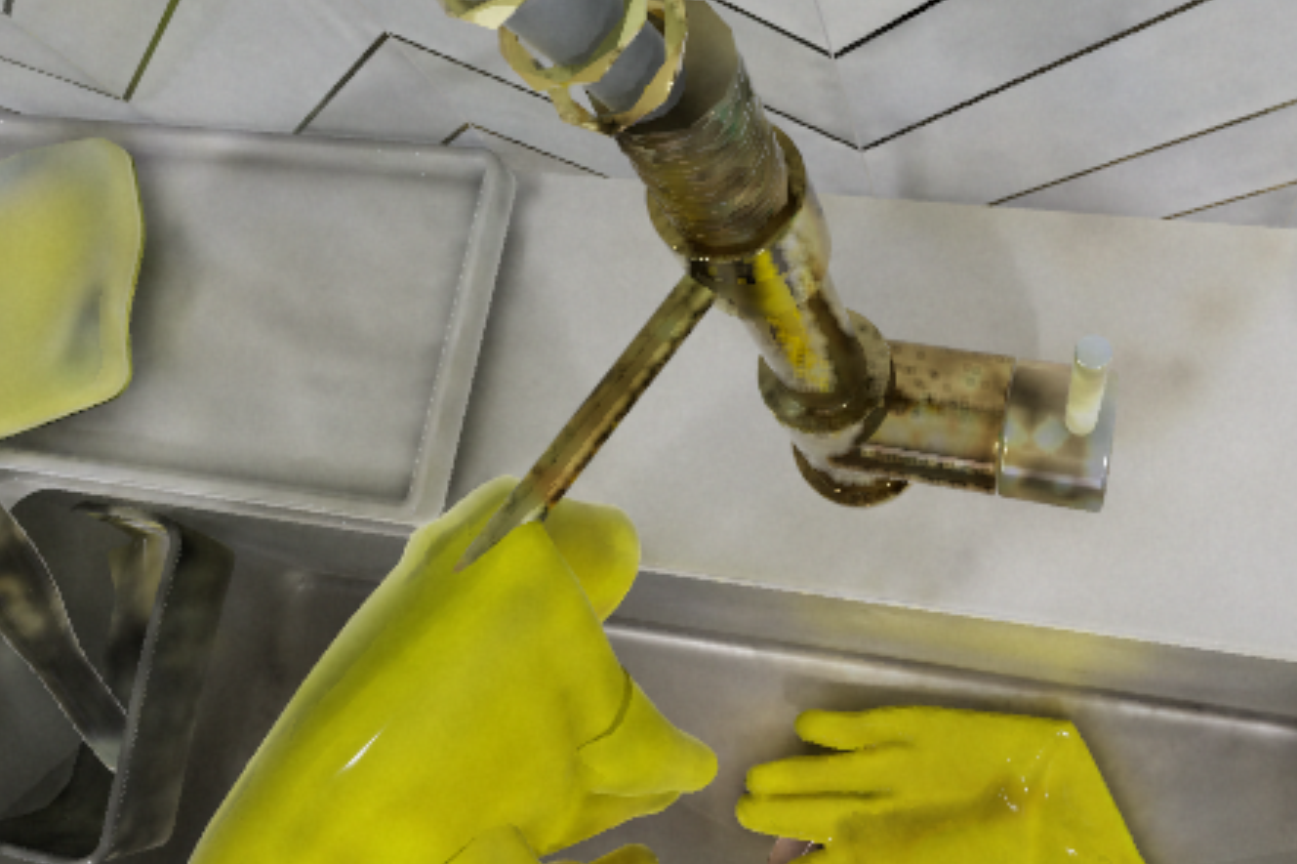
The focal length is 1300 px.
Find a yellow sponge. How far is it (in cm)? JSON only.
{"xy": [77, 253], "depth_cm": 50.7}
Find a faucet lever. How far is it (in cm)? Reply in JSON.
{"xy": [1049, 393], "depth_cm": 38.2}
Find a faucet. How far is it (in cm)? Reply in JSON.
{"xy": [724, 224], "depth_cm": 24.5}
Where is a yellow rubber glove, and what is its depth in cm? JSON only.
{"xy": [1008, 827], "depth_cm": 62.7}
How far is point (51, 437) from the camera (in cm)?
51.2
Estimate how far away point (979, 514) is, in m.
0.45
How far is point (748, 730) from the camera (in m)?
0.67
